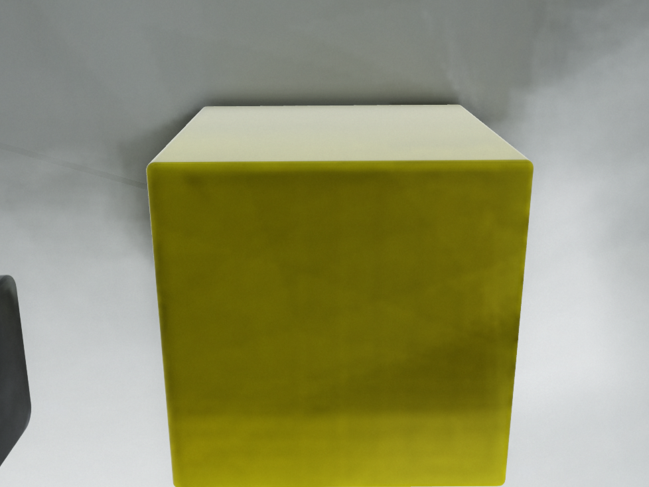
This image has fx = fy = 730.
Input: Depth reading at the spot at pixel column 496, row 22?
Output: approximately 13.4 centimetres
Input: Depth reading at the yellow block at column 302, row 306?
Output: approximately 9.8 centimetres
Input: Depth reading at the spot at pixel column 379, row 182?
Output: approximately 9.3 centimetres
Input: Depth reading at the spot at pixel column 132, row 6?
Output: approximately 13.2 centimetres
